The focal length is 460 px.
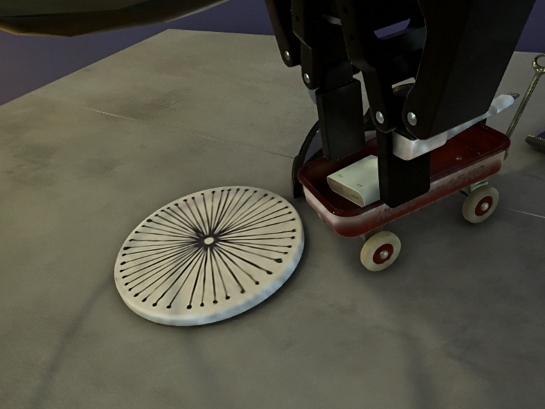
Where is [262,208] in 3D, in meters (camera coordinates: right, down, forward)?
(-0.005, 0.002, 0.270)

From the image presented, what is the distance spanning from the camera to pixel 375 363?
187 mm

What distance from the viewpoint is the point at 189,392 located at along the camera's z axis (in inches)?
7.61

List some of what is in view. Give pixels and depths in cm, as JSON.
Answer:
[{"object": "white round disc", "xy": [221, 254], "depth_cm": 24.5}]

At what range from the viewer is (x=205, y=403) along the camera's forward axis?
18.8 centimetres

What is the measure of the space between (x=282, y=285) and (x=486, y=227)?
109 mm

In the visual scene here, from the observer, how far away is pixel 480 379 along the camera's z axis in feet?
0.570

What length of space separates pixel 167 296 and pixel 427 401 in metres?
0.125

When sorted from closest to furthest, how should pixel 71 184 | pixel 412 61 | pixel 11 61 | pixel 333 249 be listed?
pixel 412 61 < pixel 333 249 < pixel 71 184 < pixel 11 61

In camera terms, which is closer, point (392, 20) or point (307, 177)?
point (392, 20)

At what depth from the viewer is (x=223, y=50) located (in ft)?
1.777

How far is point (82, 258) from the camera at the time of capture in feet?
0.905

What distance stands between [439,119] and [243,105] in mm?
286

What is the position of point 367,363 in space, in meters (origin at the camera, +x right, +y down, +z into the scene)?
(0.038, 0.064, 0.188)

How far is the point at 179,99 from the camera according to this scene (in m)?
0.444

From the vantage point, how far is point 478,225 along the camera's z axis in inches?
9.36

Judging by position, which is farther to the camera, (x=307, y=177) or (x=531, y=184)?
(x=531, y=184)

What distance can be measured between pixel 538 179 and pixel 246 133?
0.207 metres
